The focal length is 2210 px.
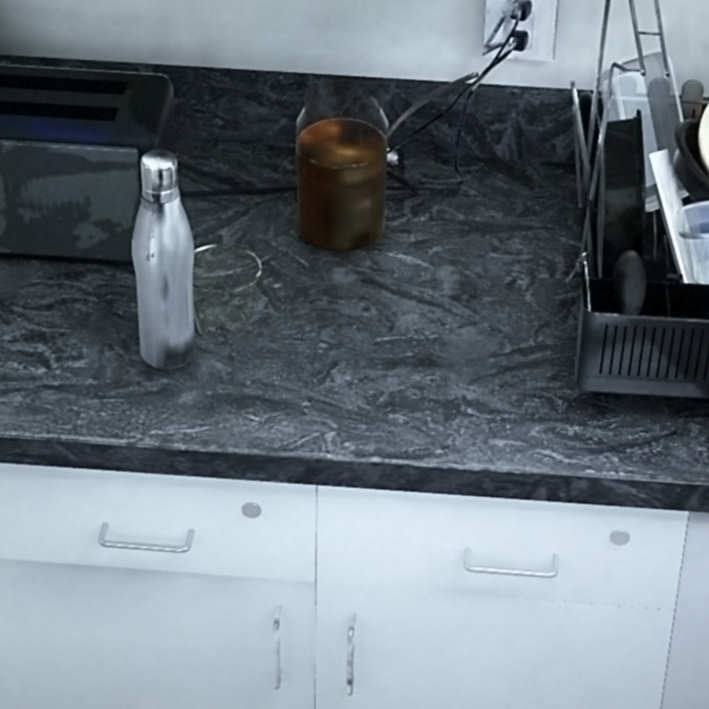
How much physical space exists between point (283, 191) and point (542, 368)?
1.492 feet

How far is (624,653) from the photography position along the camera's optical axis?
98.50 inches

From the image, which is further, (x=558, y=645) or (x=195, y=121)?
(x=195, y=121)

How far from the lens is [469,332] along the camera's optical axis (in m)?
2.520

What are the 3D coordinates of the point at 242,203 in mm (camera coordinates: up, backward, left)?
(186, -2718, 137)

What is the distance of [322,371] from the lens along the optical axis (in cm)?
246.0

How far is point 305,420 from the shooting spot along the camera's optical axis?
2.393 meters

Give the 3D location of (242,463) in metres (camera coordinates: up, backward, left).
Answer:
(-0.115, -2.360, 0.119)

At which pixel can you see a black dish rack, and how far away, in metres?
[592, 189], 2.441 metres

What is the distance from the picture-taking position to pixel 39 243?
8.509 feet

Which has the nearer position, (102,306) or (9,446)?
(9,446)

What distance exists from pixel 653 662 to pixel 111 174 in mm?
828

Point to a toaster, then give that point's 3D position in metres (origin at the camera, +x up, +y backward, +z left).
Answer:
(8, 172), at (0.208, -2.535, 0.396)

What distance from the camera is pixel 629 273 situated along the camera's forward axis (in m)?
2.319

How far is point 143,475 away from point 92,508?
0.080 metres

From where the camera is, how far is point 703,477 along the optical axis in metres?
2.328

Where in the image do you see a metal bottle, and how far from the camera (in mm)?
(170, 304), 2401 mm

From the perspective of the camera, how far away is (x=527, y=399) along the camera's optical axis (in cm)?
242.7

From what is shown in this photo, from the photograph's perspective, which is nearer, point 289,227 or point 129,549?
point 129,549

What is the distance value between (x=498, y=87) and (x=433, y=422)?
54.6 centimetres
